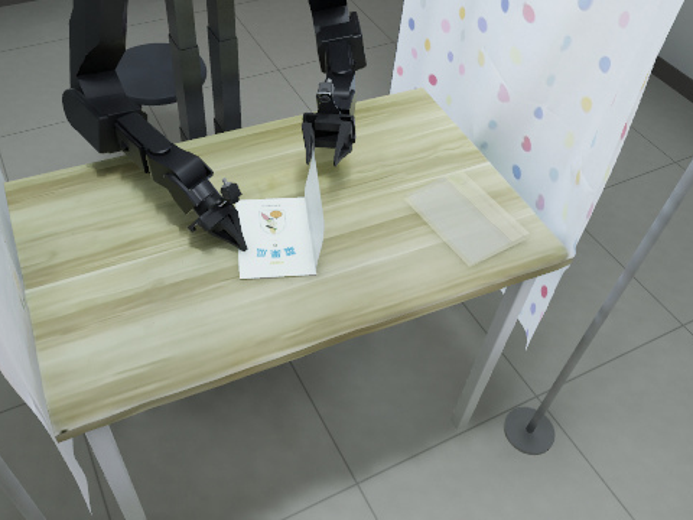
### Compute the depth of the spot at <152, 110> in camera coordinates. In metres, please. Return JSON.
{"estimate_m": 2.69}

### Depth order question: does the spot at <331, 322> come after the translucent plastic sheet @ <464, 214> going away from the camera? Return JSON.
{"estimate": false}

### Depth comparison between the spot at <282, 435> and the spot at <52, 205>: which is farther? Return JSON.
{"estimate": "spot at <282, 435>"}

### Check which of the spot at <75, 175> and the spot at <495, 397> is farther from the camera. Return JSON.
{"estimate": "spot at <495, 397>"}

### Estimate the real-world distance between the spot at <495, 397> and the translucent plastic sheet @ <464, 214>. In metres, please. Return JSON.
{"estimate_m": 0.80}

### From the spot at <331, 322>, how far is the spot at <75, 175>, in metres? Return JSON.
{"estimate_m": 0.64}

### Judge whether the spot at <288, 253> lies more than 0.7 metres away from the camera. Return JSON.
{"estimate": true}

